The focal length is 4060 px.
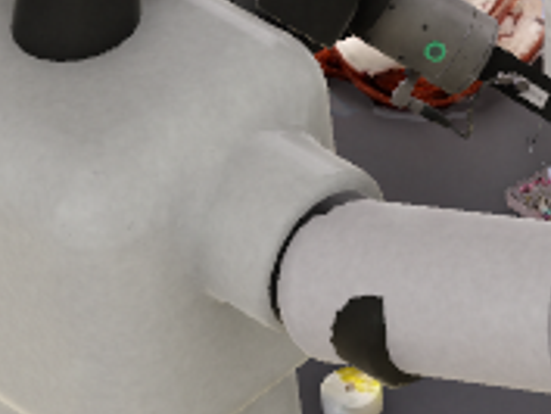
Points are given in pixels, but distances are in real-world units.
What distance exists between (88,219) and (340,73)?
848mm

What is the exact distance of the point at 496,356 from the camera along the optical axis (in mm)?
2109

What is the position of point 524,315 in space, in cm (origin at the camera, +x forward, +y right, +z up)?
(209.1, 12.8, -5.6)

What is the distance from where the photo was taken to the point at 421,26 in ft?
8.523

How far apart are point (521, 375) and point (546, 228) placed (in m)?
0.077

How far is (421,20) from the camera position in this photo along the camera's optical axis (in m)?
2.597

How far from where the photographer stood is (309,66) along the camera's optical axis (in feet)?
7.414

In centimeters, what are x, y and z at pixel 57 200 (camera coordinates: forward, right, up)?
(218.9, -11.7, 0.3)

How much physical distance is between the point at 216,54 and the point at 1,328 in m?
0.202

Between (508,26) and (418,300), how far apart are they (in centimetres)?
92.0

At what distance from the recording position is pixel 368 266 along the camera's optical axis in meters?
2.144

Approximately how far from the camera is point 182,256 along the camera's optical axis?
2.217 metres

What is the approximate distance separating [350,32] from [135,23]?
1.208 ft

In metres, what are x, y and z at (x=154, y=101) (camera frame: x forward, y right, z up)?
(2.219, -0.066, 0.058)

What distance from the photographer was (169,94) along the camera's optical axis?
7.290ft

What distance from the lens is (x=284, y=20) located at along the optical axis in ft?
8.453

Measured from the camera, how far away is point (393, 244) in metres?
2.143
